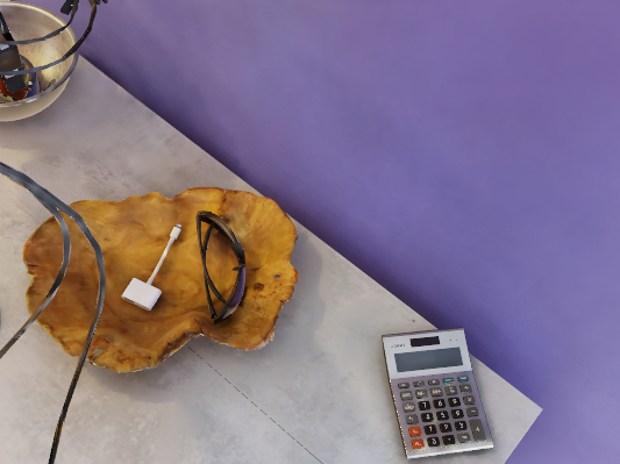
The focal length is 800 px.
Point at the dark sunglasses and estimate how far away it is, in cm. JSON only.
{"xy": [227, 312], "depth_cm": 88.4}
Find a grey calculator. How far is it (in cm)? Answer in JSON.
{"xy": [441, 425], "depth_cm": 87.1}
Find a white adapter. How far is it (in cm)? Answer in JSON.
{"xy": [141, 299], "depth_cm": 90.6}
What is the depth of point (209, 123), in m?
1.07
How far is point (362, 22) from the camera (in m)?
0.78
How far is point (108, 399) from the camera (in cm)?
85.3
